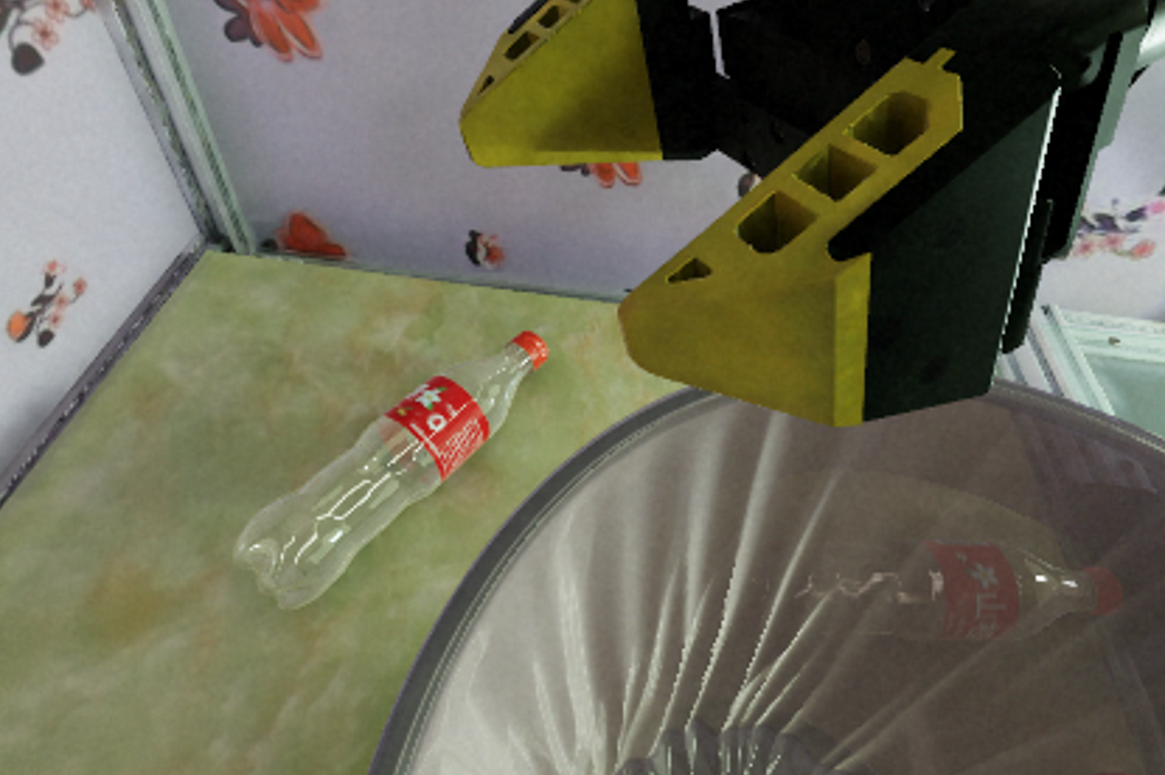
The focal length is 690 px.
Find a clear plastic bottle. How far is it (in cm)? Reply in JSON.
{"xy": [315, 526], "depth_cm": 38.9}
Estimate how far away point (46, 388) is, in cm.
48.5
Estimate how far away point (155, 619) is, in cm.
39.8
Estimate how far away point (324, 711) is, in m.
0.375
